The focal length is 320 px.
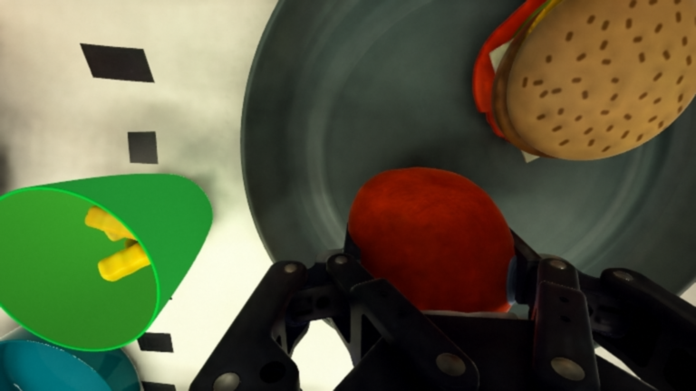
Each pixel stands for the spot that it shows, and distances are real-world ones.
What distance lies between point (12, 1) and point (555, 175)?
321 mm

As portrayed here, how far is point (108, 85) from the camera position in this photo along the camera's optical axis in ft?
0.610

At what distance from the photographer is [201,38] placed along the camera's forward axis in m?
0.176

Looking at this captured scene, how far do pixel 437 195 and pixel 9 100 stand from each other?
0.842 ft

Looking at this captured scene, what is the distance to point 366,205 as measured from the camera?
13.4 centimetres

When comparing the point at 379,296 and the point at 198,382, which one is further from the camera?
the point at 379,296

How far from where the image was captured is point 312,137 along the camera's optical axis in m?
0.182

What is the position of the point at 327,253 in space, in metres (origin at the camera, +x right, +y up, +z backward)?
(-0.009, -0.025, -0.134)

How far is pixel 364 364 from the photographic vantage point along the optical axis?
0.256 ft

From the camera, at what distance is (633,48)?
0.106 meters

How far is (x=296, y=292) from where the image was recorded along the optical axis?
11.1 cm

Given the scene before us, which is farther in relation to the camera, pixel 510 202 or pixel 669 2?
pixel 510 202

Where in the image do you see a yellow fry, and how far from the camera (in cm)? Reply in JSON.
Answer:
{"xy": [118, 266], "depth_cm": 17.0}

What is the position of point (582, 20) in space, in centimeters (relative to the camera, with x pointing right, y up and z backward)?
(8.1, 6.1, -10.9)

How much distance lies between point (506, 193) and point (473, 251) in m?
0.087

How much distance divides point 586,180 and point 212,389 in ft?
0.686

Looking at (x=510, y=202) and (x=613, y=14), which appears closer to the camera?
(x=613, y=14)

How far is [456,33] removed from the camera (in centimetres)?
16.3
